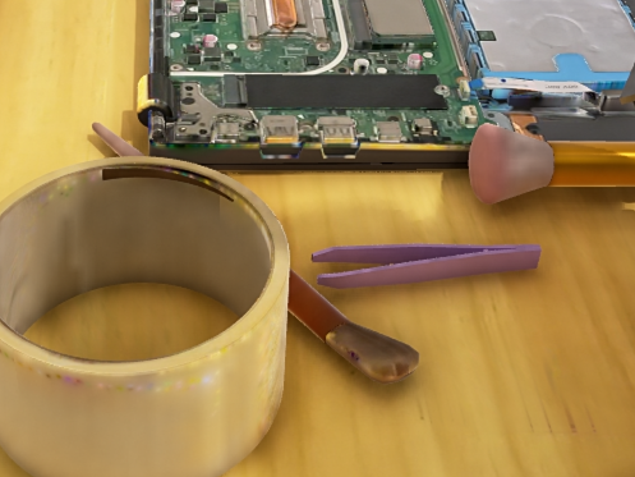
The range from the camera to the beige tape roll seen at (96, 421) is 29.8 cm.
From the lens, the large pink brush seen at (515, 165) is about 40.9 cm away.
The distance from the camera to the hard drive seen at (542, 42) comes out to 48.5 cm.
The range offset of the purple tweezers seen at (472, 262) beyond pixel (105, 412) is 9.7 cm.
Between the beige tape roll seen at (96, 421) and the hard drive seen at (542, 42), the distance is 27.0 cm.
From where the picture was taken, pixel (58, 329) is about 36.5 cm away.
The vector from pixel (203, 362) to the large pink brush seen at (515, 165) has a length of 16.0 cm.
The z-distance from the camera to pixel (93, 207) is 35.8 cm.
